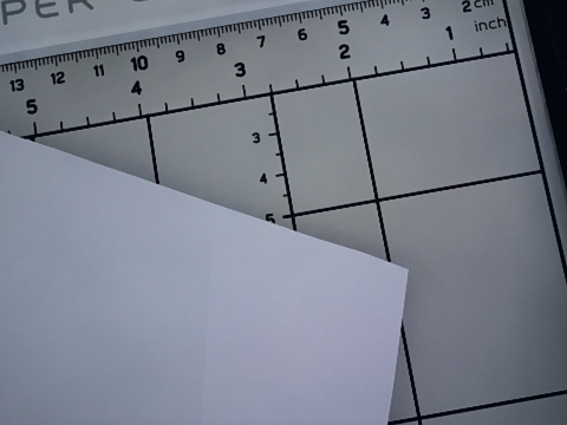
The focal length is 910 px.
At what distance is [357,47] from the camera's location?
0.216m

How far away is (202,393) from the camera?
202 millimetres

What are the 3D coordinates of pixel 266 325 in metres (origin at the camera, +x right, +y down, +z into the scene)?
(-0.004, 0.025, 0.204)

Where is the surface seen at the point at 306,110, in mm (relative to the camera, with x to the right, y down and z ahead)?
(5, -24, 214)

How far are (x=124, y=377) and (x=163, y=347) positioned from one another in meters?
0.011

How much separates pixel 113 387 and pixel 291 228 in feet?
0.175

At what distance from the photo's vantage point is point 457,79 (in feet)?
0.700

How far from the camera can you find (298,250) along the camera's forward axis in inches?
8.10

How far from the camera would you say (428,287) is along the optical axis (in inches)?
8.06

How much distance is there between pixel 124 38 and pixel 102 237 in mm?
47

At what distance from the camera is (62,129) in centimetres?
21.8

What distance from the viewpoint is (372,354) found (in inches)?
7.91

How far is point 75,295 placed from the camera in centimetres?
20.8

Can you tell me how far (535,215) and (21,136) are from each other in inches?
4.81

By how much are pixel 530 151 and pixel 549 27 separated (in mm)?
31

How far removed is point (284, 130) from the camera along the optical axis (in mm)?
214

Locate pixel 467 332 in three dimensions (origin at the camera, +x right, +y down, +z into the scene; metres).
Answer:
(0.041, 0.027, 0.202)
